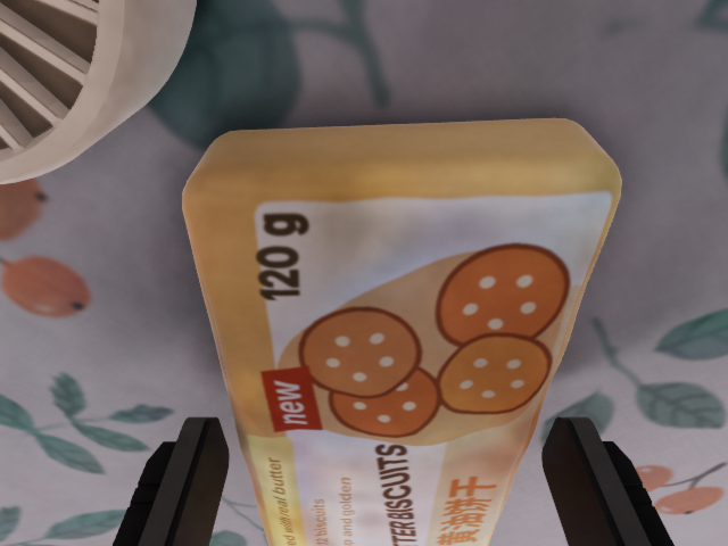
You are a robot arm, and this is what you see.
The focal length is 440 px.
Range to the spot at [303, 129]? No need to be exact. 8 cm.
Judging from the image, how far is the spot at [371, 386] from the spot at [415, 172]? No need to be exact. 5 cm.
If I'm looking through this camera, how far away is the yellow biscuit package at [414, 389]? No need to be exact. 10 cm.
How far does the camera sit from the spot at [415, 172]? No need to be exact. 7 cm.
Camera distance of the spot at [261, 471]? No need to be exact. 12 cm.
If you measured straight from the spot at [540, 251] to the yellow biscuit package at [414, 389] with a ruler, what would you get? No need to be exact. 4 cm.
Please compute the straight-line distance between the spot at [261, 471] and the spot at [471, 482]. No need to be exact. 6 cm.
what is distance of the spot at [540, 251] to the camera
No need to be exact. 8 cm.
